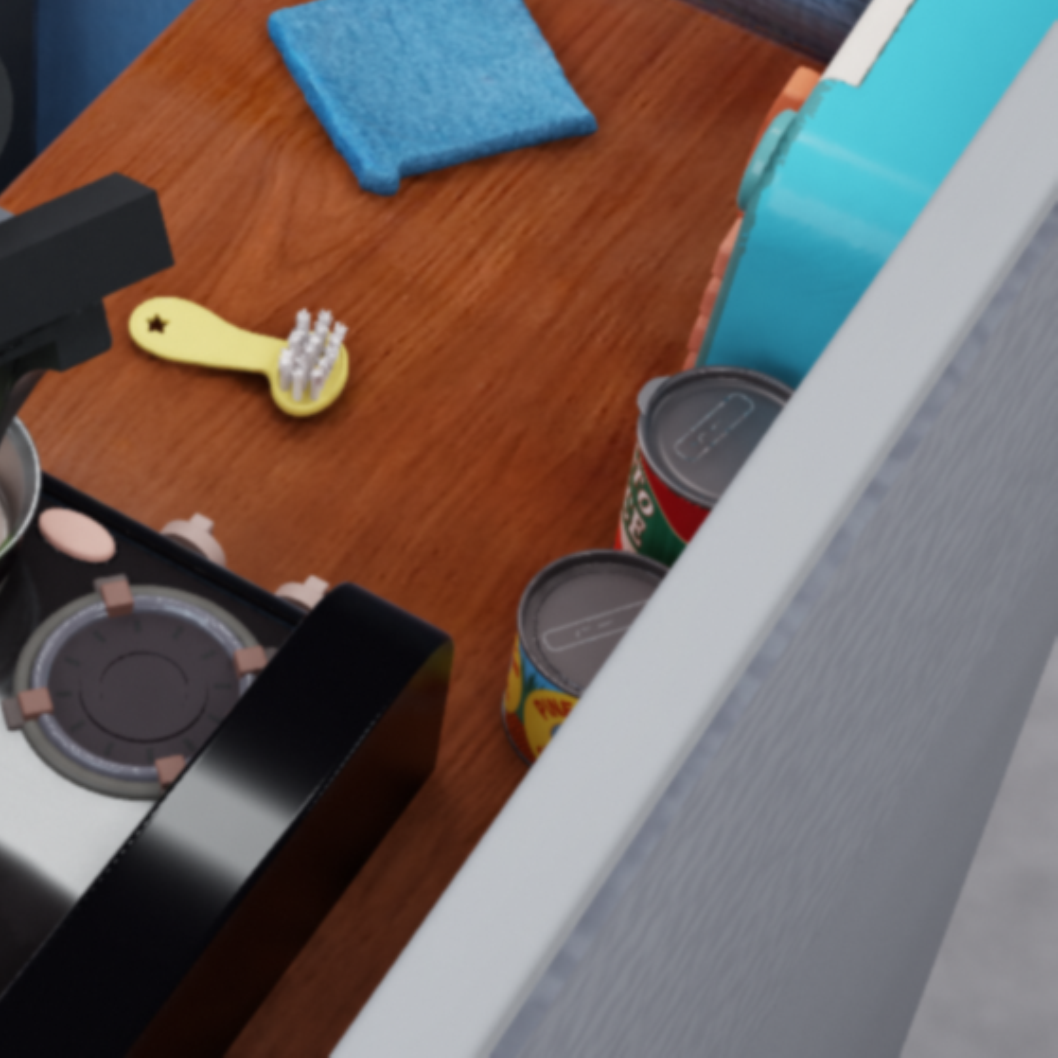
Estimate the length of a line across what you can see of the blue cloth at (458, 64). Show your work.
True size ≈ 10.7 cm
Opposite edges: (312, 110), (544, 38)
Size in the image = sqrt((544 - 312)^2 + (110 - 38)^2) = 243 px
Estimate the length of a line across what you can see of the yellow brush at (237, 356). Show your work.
True size ≈ 7.9 cm
Opposite edges: (144, 349), (347, 365)
Size in the image = sqrt((347 - 144)^2 + (365 - 349)^2) = 204 px
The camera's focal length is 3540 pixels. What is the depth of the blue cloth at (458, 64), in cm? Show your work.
Depth = focal length * true size / size in the image = 3540 * 10.7 / 243 = 155.9 cm
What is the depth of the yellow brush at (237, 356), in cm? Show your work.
Depth = focal length * true size / size in the image = 3540 * 7.9 / 204 = 137.1 cm
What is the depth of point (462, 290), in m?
1.406
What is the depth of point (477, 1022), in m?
0.852
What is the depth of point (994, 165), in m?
1.063
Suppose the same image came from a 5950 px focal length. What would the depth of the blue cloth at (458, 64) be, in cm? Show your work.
Depth = focal length * true size / size in the image = 5950 * 10.7 / 243 = 262.0 cm
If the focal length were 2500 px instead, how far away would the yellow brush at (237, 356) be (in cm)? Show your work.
Depth = focal length * true size / size in the image = 2500 * 7.9 / 204 = 96.8 cm
